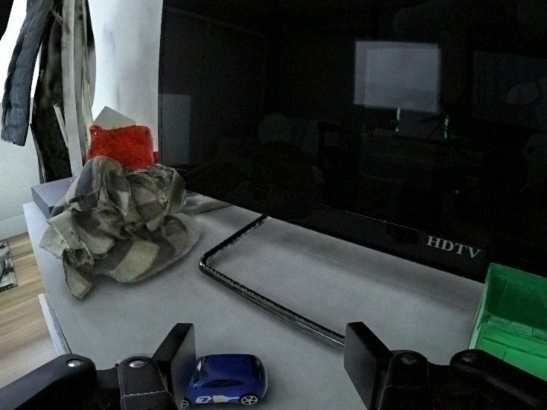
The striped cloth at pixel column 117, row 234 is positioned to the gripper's left.
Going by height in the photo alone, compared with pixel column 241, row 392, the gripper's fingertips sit higher.
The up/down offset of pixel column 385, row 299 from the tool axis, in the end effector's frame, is 27 millimeters down.
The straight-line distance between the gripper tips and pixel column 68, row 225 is 232 millimeters.
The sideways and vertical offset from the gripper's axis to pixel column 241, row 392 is 16 millimeters to the left and 51 millimeters down.
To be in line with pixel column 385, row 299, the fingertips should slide 112 millimeters to the right.
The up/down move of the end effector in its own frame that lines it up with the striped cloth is 31 millimeters up.
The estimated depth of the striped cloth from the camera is 295 millimeters.
